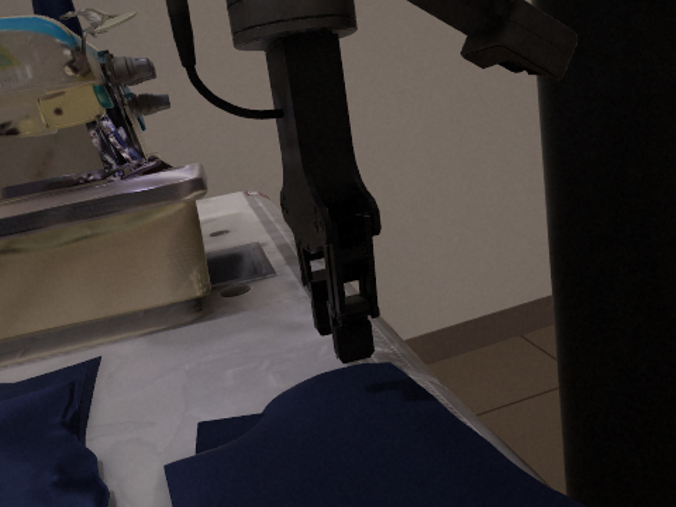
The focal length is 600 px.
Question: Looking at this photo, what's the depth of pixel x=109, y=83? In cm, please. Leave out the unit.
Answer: 49.7

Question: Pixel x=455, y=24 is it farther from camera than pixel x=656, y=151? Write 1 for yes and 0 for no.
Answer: 0

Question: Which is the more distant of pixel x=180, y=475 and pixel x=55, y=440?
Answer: pixel x=55, y=440

